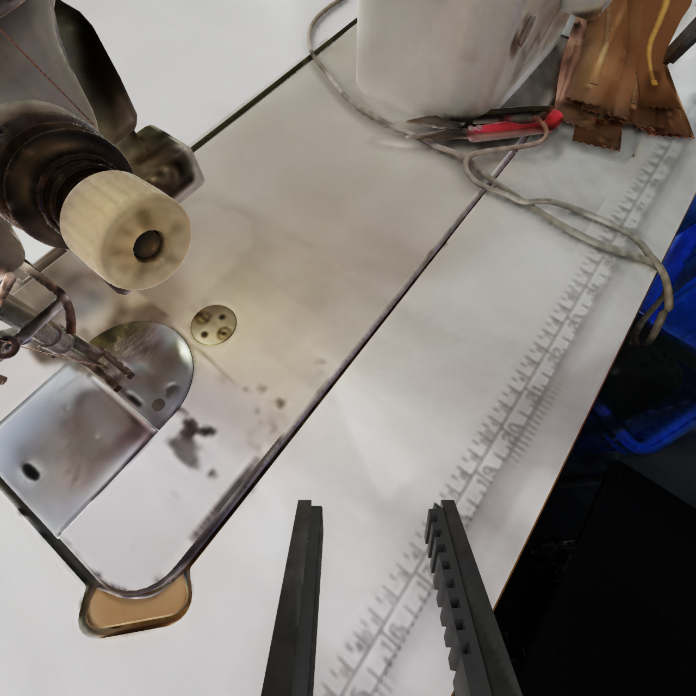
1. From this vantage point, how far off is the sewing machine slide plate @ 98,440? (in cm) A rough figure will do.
Around 18 centimeters.
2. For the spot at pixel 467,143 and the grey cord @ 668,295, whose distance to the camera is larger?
The spot at pixel 467,143.
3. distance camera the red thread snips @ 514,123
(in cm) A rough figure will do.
Around 25 centimeters.
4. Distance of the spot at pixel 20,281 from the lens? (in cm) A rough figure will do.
Around 21 centimeters.
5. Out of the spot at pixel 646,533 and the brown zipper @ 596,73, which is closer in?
The brown zipper @ 596,73.
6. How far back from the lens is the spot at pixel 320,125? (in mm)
Around 264 millimeters.
